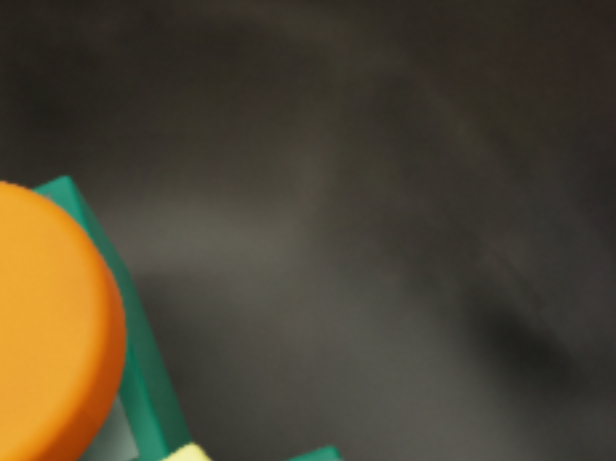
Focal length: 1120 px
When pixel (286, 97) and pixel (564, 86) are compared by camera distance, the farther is pixel (286, 97).
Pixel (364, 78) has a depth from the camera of 145 mm.
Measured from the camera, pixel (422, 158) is 144 mm away.
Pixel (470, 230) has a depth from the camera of 142 mm.
